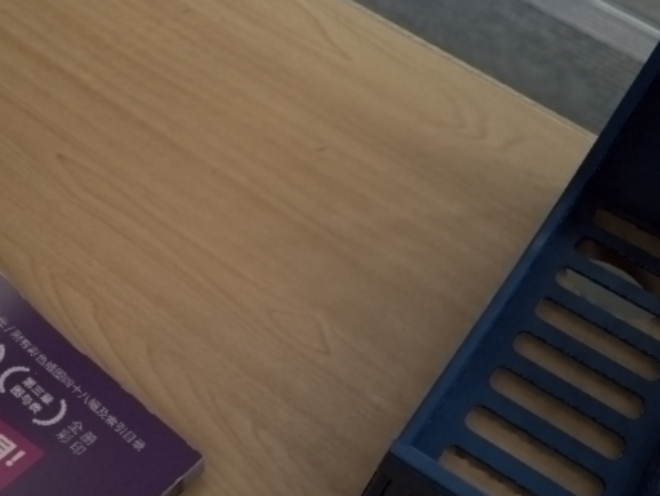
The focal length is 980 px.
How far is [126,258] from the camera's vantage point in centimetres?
41.2

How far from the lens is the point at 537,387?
416 millimetres

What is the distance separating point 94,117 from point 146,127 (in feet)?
0.084

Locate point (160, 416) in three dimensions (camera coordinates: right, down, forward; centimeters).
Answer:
(-6.4, 6.4, 36.4)

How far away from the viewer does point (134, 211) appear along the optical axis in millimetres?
431

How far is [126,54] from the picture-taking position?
1.647 ft

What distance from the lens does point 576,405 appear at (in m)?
0.413

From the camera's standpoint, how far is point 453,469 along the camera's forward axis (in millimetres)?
383

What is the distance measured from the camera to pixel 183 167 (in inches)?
18.01

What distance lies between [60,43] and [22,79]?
1.37 inches

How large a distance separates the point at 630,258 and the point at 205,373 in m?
0.213

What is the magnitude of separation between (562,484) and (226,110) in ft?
0.771

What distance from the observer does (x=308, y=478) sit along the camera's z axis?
363mm

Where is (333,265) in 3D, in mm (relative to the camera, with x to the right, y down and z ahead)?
(1, 8, 438)

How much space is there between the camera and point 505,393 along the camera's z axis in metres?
0.414

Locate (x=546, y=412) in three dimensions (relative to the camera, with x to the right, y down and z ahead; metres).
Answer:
(0.086, 0.067, 0.413)

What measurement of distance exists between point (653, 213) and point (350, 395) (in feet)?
0.619
